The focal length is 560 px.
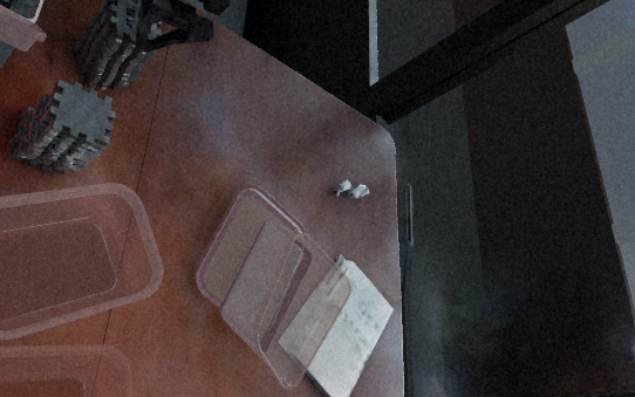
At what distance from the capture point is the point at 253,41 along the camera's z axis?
2010mm

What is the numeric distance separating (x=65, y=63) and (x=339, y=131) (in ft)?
1.393

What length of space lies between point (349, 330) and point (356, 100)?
81.3 cm

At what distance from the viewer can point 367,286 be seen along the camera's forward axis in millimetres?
785

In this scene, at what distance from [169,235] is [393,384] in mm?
380

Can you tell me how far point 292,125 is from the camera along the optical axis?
2.665 feet

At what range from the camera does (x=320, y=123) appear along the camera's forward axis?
0.860 m

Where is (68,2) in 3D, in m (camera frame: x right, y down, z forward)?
(-0.277, -0.217, 0.620)

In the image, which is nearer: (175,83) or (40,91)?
(40,91)

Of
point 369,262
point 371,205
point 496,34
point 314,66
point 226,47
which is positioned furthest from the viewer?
point 314,66

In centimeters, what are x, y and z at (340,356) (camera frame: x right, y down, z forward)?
(2.9, 19.9, 70.1)

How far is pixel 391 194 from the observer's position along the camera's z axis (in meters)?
0.926

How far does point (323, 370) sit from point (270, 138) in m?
0.315

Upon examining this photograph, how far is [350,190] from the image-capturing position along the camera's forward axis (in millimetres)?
837

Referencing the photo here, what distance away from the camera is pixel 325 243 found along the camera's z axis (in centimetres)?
77.3

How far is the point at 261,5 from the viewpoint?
6.947 ft

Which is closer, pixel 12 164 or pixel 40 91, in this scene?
pixel 12 164
